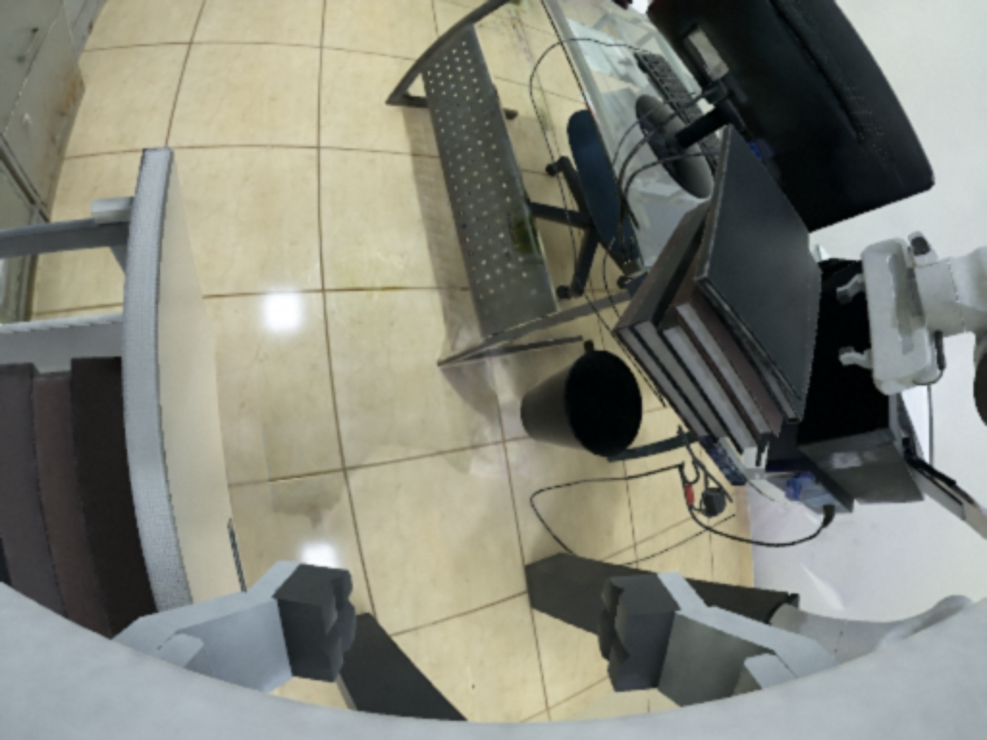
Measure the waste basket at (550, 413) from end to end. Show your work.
Physical size ≈ 34.9 cm
Edges: (520, 403), (641, 403)
Apparent size = 641 - 520 = 121 px
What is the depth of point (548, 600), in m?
1.171
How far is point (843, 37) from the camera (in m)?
0.381
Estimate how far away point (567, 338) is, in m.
1.443
